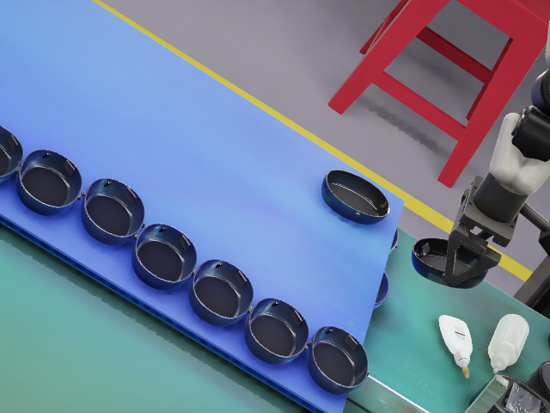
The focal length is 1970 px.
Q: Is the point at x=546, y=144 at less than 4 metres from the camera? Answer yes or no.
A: Yes
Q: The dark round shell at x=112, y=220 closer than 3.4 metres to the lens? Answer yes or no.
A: Yes
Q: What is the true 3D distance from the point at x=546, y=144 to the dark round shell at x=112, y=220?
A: Around 0.52 metres
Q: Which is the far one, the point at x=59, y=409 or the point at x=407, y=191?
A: The point at x=407, y=191
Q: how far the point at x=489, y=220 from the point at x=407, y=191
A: Around 1.88 metres
